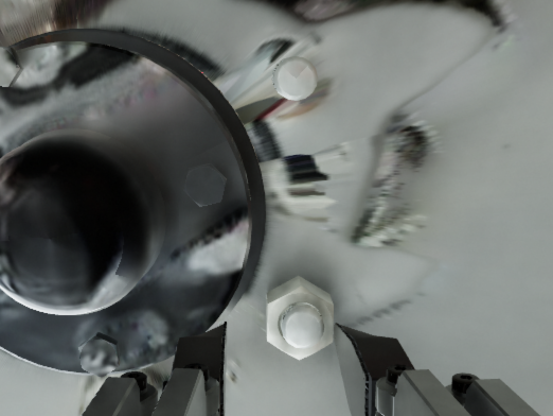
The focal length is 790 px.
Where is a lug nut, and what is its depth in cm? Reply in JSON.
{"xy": [297, 287], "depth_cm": 23.4}
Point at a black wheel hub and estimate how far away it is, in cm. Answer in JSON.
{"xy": [47, 159], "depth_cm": 18.9}
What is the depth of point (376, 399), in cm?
16.6
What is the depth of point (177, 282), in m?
0.225
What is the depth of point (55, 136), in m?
0.204
